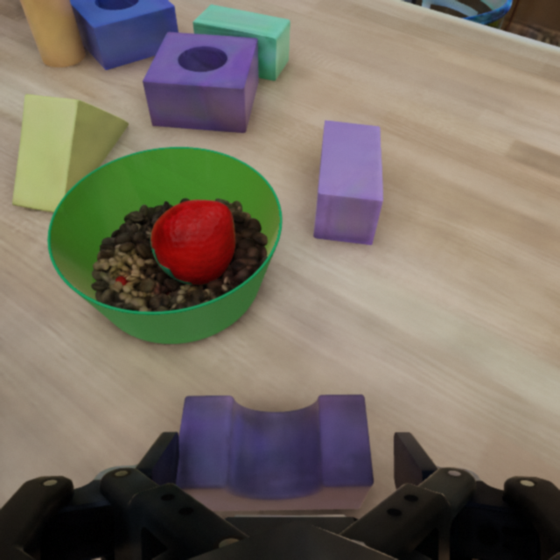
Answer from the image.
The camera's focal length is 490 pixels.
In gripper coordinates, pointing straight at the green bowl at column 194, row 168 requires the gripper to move up.
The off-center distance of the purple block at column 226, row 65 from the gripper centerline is 43 millimetres to the left.
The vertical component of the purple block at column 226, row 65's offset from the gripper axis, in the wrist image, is 226 millimetres up.
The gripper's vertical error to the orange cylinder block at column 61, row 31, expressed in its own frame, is 272 millimetres up.
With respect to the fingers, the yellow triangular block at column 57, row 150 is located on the left.
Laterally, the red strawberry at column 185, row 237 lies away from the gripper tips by 50 millimetres to the left.
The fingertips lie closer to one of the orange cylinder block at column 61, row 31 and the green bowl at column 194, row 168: the green bowl.
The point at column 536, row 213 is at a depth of 332 millimetres.
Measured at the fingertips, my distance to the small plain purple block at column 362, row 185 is 159 millimetres.
